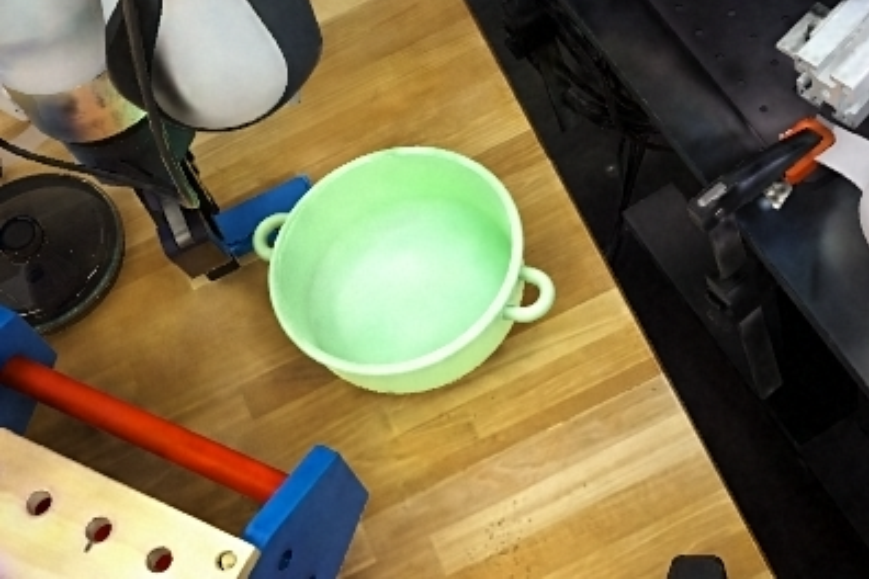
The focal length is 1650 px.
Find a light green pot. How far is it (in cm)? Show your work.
Location: (411, 288)
Endpoints: (283, 330), (517, 213)
Span in the image = sqrt((517 - 283)**2 + (330 - 213)**2) = 262 px
Real span ~ 15.4 cm
Distance from the camera = focal length * real span / span in the image = 1650 * 15.4 / 262 = 97.0 cm
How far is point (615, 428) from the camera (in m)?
0.957
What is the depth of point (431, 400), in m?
0.989
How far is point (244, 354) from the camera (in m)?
1.030
